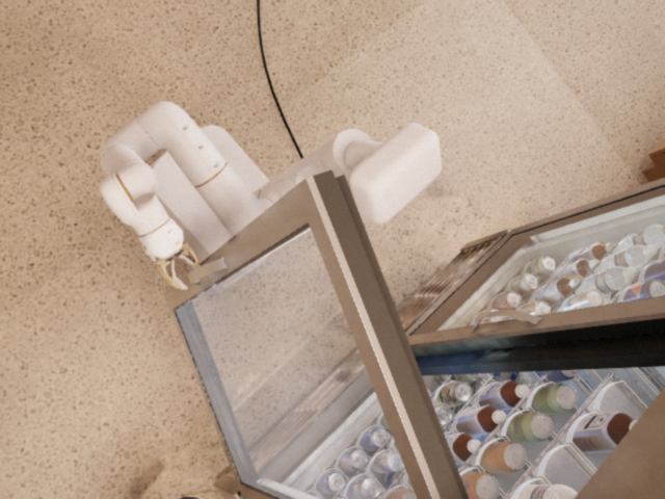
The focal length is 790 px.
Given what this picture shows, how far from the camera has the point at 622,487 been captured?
3.715 ft

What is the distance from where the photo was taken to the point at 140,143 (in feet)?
6.728

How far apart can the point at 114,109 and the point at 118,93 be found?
0.068 m

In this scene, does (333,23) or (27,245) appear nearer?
(27,245)

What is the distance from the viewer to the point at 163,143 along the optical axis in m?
2.081

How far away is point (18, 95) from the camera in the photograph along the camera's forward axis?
284.1 centimetres

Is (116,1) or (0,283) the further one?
(116,1)

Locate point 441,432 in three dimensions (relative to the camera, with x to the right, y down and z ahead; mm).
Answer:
(159, 269, 1160)

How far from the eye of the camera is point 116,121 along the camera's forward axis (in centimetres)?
295.0

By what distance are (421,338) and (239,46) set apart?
144.1 centimetres

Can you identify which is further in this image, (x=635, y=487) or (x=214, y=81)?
(x=214, y=81)

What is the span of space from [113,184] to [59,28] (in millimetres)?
1491

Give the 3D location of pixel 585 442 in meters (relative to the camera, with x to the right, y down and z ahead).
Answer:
(0.501, 0.382, 1.565)

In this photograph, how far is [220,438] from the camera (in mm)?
2395

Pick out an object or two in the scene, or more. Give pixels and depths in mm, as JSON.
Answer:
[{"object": "orange cylindrical container", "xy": [511, 462], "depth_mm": 1696}, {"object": "green cylindrical container", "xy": [558, 402], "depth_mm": 1760}, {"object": "fridge door", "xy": [278, 319], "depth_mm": 1495}]

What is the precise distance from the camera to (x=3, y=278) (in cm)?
272.3

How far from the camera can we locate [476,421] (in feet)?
6.352

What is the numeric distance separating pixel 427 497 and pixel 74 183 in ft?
6.927
